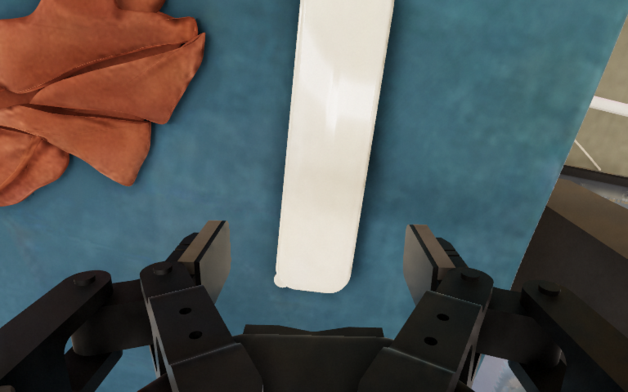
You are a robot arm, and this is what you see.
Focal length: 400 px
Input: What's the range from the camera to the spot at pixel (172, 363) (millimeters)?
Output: 69mm.
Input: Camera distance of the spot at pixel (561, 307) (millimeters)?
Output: 96mm.
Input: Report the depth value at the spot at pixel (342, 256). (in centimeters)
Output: 26.4cm.
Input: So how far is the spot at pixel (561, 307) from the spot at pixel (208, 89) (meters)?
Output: 0.224m.
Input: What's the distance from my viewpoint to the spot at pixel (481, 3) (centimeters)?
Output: 23.4cm.
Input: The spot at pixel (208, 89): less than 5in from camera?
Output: No.
